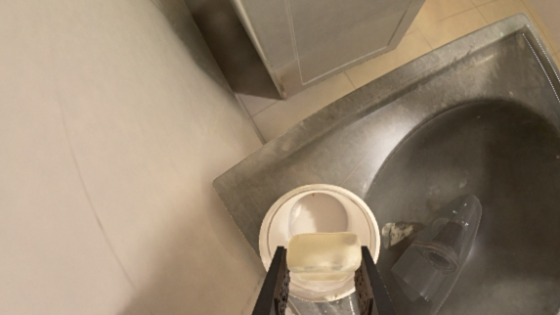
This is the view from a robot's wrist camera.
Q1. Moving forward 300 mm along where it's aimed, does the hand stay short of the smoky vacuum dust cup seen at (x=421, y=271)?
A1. No

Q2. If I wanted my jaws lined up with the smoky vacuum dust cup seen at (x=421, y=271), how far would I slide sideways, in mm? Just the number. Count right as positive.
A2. +179

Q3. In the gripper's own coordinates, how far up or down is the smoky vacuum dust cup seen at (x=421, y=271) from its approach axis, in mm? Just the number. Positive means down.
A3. +182

